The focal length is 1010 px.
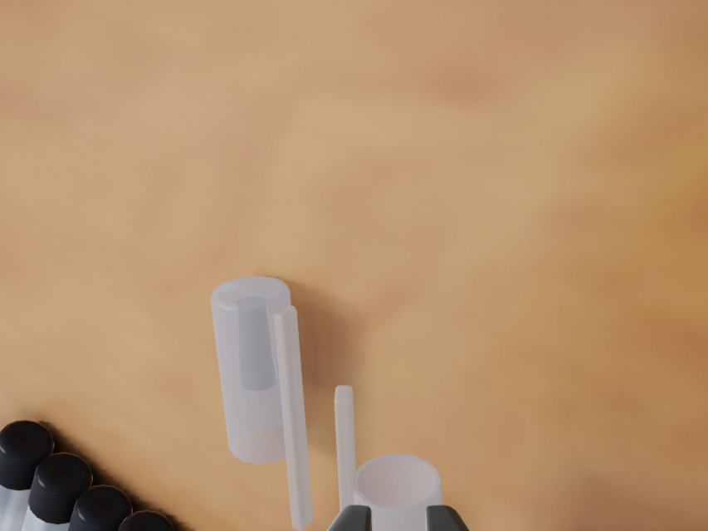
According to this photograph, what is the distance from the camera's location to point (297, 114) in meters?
0.126

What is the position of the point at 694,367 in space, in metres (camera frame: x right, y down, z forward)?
(0.039, 0.012, 0.114)

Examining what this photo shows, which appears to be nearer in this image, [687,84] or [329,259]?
[687,84]

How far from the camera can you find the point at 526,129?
0.370ft

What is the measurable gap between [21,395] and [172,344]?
0.038m

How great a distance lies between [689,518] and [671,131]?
0.157 feet

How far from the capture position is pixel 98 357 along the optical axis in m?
0.160

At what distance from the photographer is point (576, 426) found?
124mm

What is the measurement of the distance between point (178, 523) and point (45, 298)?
43 millimetres

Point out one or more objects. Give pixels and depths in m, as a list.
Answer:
- translucent pen cap [417, 480]: 0.119 m

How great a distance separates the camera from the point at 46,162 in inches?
5.89

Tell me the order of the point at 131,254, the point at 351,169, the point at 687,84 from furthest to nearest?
1. the point at 131,254
2. the point at 351,169
3. the point at 687,84

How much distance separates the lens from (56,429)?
17.2 cm

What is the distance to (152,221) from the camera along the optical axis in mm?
144

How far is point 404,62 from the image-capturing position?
0.117 m

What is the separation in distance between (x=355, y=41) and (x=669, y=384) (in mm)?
54

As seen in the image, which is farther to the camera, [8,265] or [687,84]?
[8,265]

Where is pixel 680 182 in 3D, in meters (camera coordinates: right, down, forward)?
(0.035, -0.009, 0.107)
